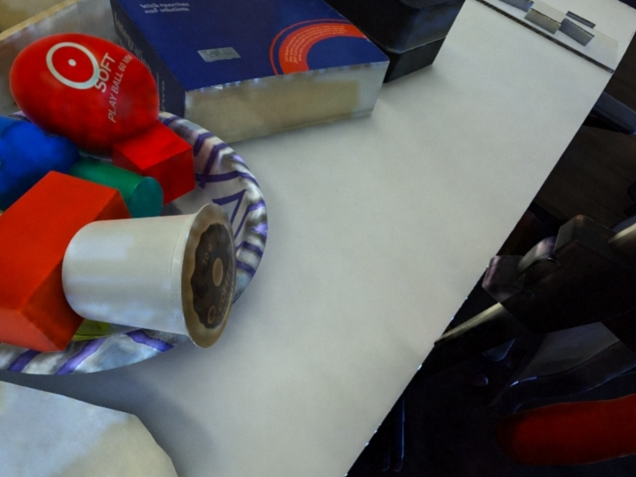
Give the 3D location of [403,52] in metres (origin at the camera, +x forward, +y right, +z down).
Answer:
(0.353, 0.083, -0.184)

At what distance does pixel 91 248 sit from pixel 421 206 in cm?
23.1

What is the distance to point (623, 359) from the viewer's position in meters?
0.37

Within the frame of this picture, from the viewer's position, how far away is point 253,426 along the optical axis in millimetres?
150

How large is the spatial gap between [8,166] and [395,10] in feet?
1.07

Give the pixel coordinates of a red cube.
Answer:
(151, 157)

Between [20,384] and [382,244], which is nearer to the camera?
[20,384]

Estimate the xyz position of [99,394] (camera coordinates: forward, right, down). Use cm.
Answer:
(13.9, -9.6, 6.8)

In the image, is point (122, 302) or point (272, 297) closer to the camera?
point (122, 302)

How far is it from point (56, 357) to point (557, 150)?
0.47 m

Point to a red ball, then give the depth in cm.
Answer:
(58,74), 13.4 cm

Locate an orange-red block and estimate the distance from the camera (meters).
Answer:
(4, 285), 0.093 meters

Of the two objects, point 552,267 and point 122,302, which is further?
point 552,267

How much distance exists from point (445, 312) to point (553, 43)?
0.64 m

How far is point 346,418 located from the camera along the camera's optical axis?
0.17 m

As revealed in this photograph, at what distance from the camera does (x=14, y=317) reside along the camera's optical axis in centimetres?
9.4

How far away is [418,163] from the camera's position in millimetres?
307

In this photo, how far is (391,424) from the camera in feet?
2.66

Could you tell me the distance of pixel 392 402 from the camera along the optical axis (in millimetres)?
177

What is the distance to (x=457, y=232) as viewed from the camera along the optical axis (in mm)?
269
